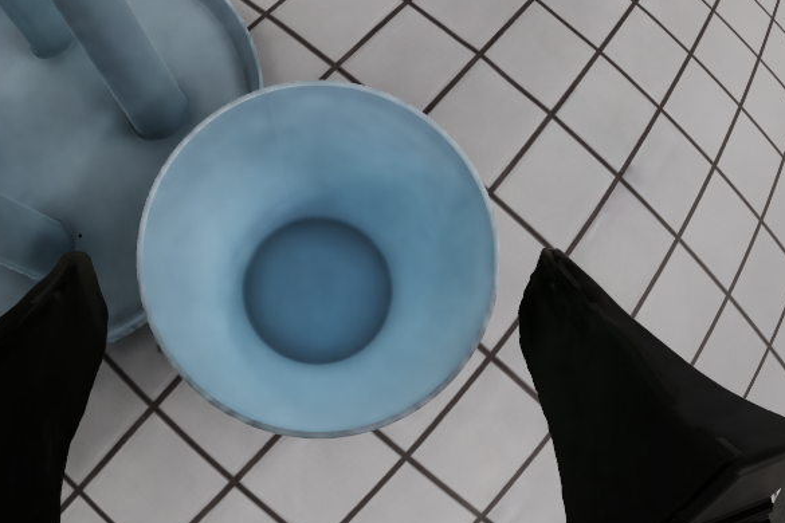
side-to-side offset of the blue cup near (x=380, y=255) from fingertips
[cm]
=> Right by 2.0 cm.
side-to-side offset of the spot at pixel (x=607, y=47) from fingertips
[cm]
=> Right by 13.2 cm.
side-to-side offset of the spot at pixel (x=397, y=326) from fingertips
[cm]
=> Right by 2.3 cm.
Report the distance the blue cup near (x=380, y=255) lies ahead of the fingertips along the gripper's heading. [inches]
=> 2.2 in.
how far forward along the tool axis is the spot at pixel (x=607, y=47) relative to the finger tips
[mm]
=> 136 mm.
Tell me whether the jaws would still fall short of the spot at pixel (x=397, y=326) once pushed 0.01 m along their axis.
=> Yes.
